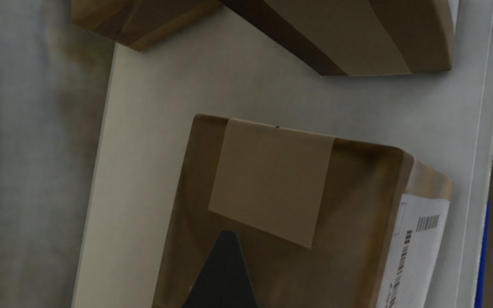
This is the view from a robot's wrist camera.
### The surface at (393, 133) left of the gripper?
No

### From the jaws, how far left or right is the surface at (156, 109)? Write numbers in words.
Left: four inches

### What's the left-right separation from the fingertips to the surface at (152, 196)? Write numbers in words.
Left: four inches

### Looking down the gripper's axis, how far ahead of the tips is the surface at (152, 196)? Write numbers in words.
Eight inches

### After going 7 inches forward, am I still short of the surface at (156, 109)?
Yes

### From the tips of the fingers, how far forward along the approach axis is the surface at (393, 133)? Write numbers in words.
Five inches

